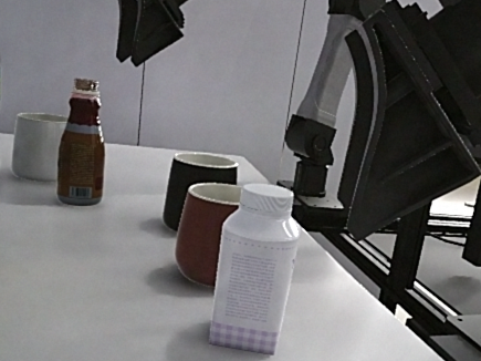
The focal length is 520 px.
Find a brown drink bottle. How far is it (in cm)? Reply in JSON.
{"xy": [81, 175], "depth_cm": 69.0}
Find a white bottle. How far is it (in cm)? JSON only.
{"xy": [241, 303], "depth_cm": 40.5}
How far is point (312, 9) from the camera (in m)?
1.319
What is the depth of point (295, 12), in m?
1.305
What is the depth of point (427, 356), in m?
0.457
